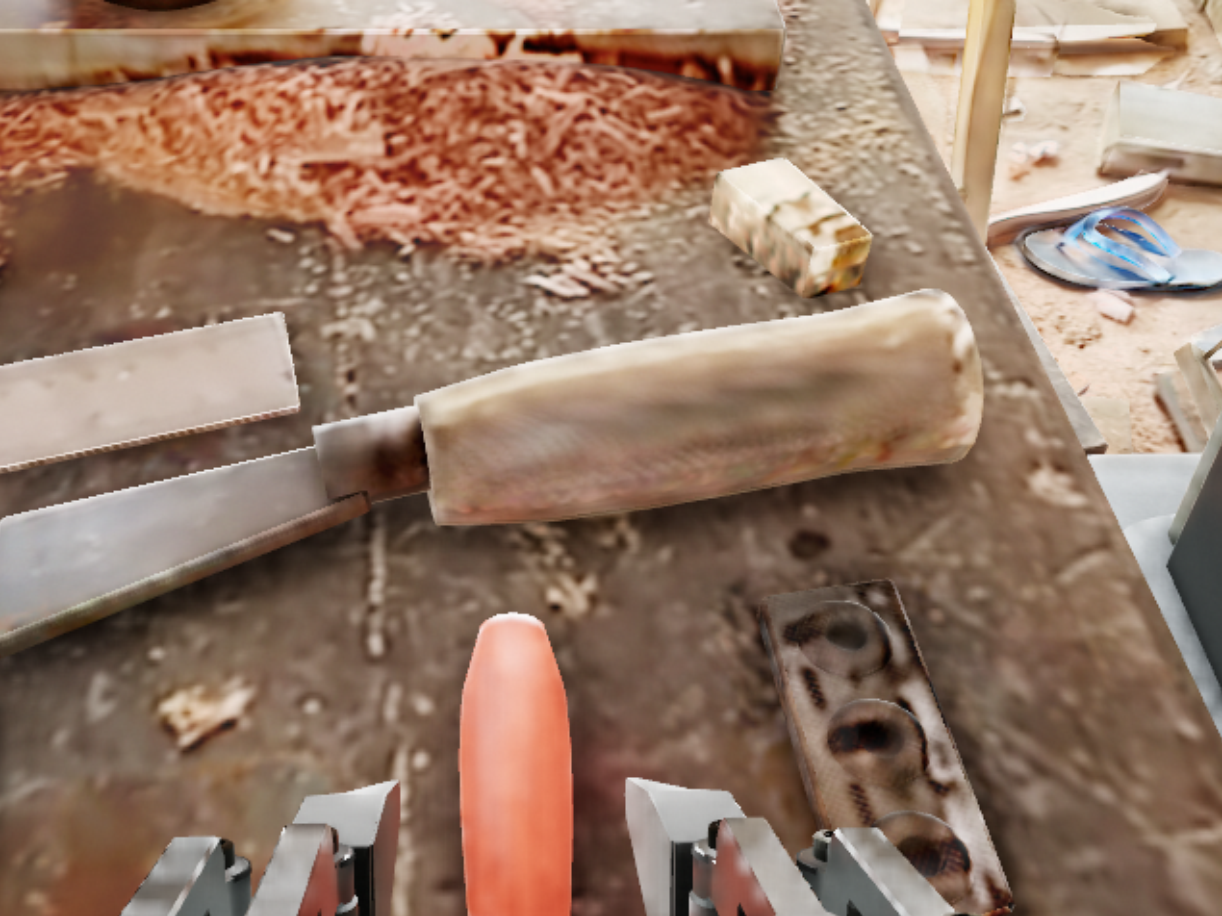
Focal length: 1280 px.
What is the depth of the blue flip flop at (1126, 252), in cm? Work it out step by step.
Actual size: about 11.3 cm
Endpoints: (1126, 206), (1126, 290)
Apparent size = 290 - 206 = 84 px
Distance = focal length * actual size / apparent size = 1280 * 11.3 / 84 = 172.2 cm
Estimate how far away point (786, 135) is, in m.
0.405
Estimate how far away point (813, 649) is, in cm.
27.2
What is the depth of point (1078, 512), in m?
0.305
